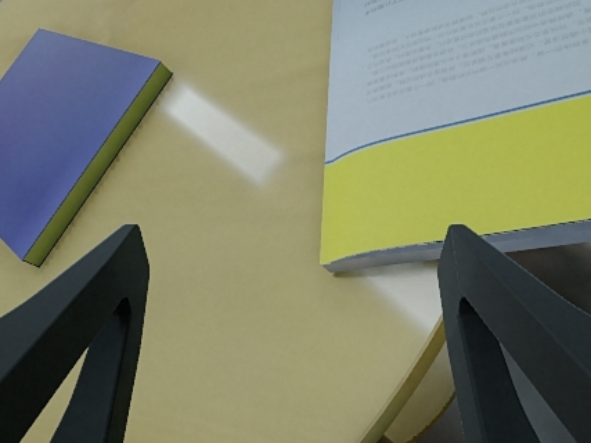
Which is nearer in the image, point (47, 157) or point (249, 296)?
point (249, 296)

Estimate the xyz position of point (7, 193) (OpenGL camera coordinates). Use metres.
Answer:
(-0.193, 0.019, -0.347)

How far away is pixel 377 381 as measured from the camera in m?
0.18

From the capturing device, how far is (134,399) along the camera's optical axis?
0.767ft

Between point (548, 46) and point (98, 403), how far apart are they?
0.617 ft

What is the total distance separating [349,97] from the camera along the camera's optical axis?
23.1cm

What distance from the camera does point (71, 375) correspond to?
0.854 feet

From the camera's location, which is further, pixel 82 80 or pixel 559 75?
pixel 82 80

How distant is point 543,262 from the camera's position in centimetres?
88.0

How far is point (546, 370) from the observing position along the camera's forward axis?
0.226 feet

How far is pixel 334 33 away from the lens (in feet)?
0.85

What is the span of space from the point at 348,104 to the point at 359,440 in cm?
13.6

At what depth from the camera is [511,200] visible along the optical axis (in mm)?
173

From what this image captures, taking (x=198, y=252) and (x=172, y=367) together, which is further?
(x=198, y=252)

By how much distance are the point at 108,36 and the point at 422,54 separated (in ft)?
0.91

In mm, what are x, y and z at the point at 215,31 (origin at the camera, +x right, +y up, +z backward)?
(-51, 121, -331)

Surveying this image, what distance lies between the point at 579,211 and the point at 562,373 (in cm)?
11.2
